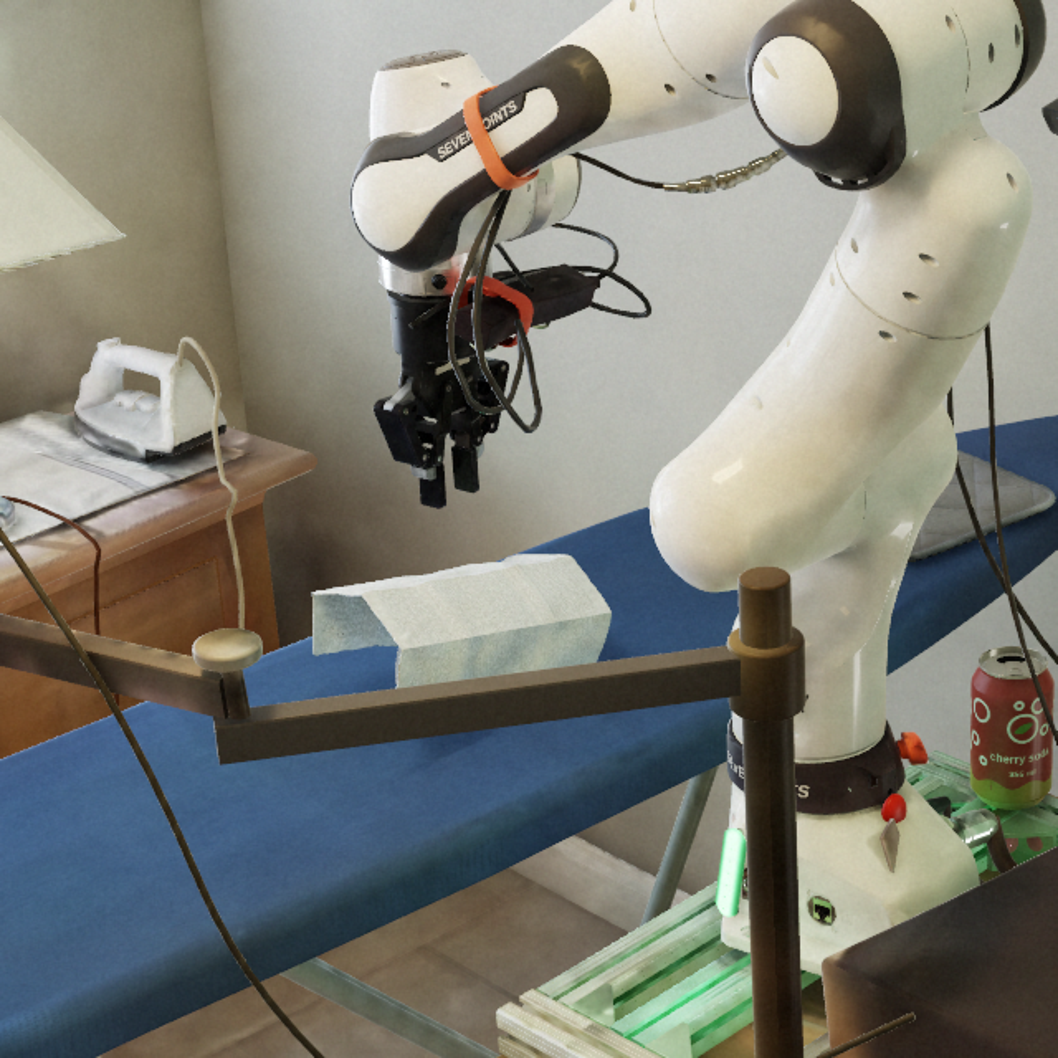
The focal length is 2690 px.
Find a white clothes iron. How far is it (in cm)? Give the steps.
Pixel: (124, 415)
Opposite edges: (132, 461), (162, 352)
Size in the image = √((162 - 132)² + (461 - 352)²) = 113 px
Physical size ≈ 14.3 cm
Distance from the camera = focal length · physical size / size in the image = 2690 · 14.3 / 113 = 340.4 cm
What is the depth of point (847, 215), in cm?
285.8
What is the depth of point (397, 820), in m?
2.074
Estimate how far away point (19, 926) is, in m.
1.965
